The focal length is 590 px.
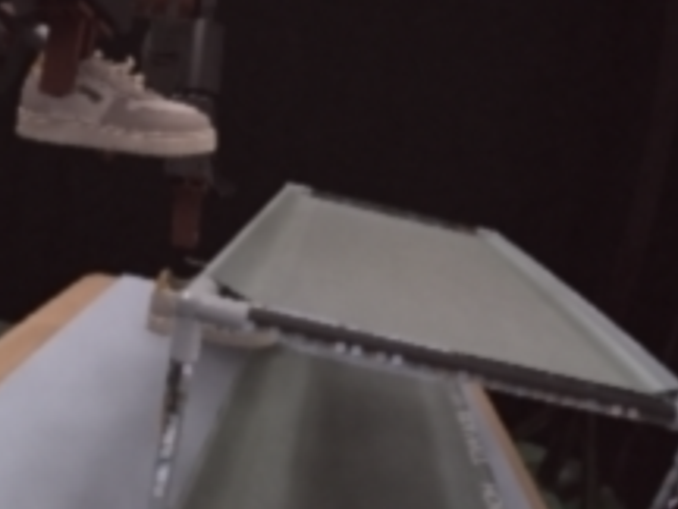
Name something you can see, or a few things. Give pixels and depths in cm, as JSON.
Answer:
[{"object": "cream sneaker", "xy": [95, 102], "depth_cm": 39.4}]

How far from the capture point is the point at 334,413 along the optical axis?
1.904 feet

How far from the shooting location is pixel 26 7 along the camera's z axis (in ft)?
1.253

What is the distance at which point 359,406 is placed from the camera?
23.94 inches

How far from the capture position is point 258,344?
666 mm

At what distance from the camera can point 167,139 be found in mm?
399

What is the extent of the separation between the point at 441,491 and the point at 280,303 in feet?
0.982

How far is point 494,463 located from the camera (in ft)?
1.832

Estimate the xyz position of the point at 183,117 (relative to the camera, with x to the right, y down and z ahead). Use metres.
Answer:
(-0.109, -0.099, 0.408)

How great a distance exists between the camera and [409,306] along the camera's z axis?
1.068ft

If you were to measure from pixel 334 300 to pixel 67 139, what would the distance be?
24.7cm

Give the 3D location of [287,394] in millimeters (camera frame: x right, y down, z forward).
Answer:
(-51, 142, 592)

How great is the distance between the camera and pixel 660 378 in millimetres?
288
